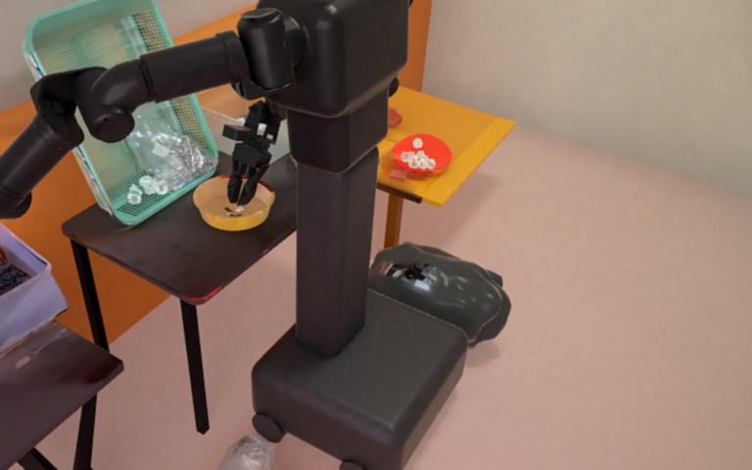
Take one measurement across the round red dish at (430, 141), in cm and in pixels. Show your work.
Real size ≈ 22.2 cm
Edge pixels: (390, 154), (452, 154)
Apparent size = 452 - 390 = 62 px
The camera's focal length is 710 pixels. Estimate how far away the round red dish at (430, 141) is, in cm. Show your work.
Distance from the camera = focal length × real size / apparent size = 710 × 22.2 / 62 = 254.2 cm
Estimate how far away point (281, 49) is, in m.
1.270
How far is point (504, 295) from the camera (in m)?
2.199
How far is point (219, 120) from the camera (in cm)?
200.1
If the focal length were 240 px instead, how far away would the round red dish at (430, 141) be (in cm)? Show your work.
Distance from the camera = focal length × real size / apparent size = 240 × 22.2 / 62 = 85.9 cm
